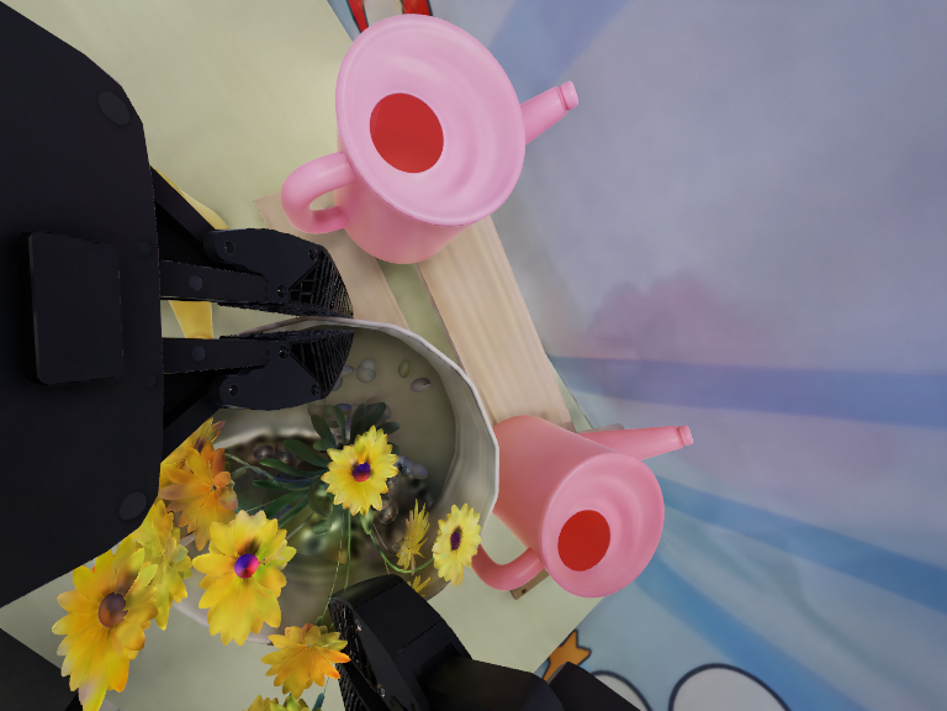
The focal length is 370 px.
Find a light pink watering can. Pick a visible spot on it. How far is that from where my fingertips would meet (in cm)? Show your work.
Where the fingertips would meet: at (345, 324), depth ~ 19.7 cm
Light pink watering can: at (424, 126), depth ~ 26.3 cm
Forward = object depth - fingertip depth = 26.3 - 19.7 = 6.6 cm
Right of the fingertips ~ 3.4 cm
Down from the fingertips ~ -14.8 cm
Total distance = sqrt(forward**2 + right**2 + down**2) = sqrt(6.6**2 + 3.4**2 + (-14.8)**2) = 16.6 cm
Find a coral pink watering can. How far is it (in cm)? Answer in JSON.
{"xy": [566, 489], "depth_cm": 22.4}
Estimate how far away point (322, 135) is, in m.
0.391
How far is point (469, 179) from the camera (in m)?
0.190
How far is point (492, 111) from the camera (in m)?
0.193
